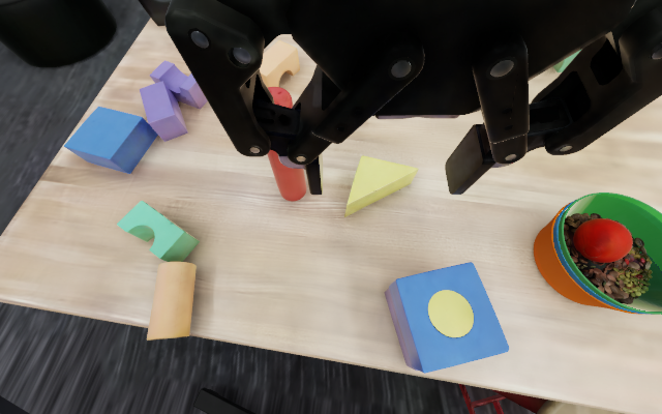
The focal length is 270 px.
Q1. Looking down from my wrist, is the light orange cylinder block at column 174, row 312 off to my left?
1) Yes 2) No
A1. 1

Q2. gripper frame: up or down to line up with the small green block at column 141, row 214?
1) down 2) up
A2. 2

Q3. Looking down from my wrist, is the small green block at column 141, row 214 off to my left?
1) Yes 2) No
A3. 1

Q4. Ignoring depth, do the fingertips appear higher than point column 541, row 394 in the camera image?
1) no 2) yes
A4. 2

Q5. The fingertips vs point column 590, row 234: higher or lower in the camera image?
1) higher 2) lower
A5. 1

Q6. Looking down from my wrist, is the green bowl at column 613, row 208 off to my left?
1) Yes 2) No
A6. 2

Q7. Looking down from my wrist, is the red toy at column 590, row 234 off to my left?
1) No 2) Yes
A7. 1

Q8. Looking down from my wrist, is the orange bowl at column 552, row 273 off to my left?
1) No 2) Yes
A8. 1

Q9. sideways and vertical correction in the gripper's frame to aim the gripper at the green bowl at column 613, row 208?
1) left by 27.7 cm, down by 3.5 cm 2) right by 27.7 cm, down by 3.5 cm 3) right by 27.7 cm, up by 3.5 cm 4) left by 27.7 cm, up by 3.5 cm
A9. 3

